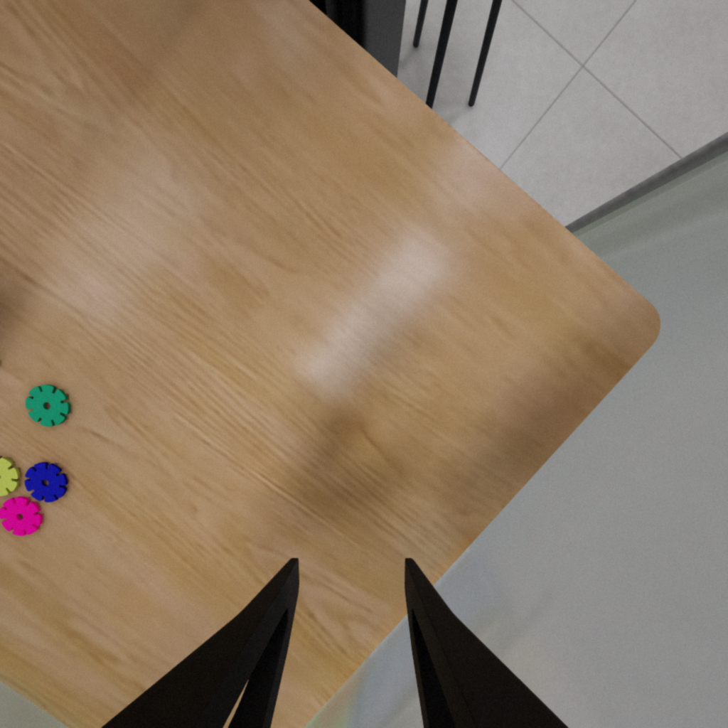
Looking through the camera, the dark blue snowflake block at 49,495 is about 19.7cm away.
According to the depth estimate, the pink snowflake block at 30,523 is 20.0cm from the camera.
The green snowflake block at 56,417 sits 19.2cm from the camera.
